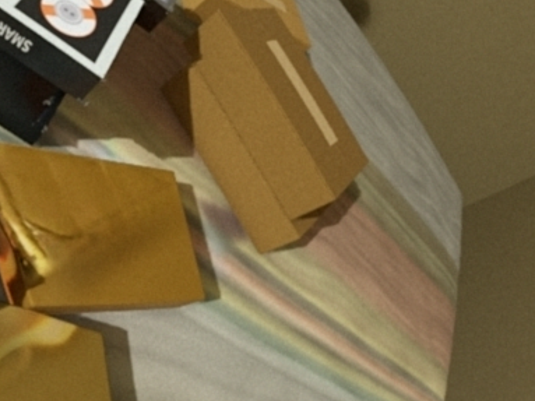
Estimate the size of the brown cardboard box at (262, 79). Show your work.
Actual size ≈ 20.2 cm
Edge pixels: (220, 9), (335, 199)
Apparent size = sqrt((335 - 220)^2 + (199 - 9)^2) = 222 px
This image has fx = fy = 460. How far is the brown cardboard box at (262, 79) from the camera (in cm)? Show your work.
Depth = focal length * actual size / apparent size = 460 * 20.2 / 222 = 41.9 cm
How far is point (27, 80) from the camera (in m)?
0.29
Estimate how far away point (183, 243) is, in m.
0.37
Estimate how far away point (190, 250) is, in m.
0.37
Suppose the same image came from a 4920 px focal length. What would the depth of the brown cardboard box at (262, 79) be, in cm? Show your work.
Depth = focal length * actual size / apparent size = 4920 * 20.2 / 222 = 447.7 cm
